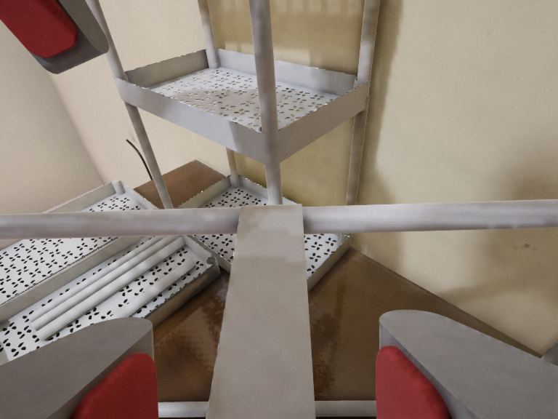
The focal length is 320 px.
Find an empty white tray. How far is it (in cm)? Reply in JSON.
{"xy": [48, 257], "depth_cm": 60.7}
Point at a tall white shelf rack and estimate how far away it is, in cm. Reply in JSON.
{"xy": [185, 68], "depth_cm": 54.8}
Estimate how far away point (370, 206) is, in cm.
18.0
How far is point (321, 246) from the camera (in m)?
0.590
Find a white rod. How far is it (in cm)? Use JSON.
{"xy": [152, 292], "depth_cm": 51.4}
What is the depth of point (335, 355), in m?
0.438
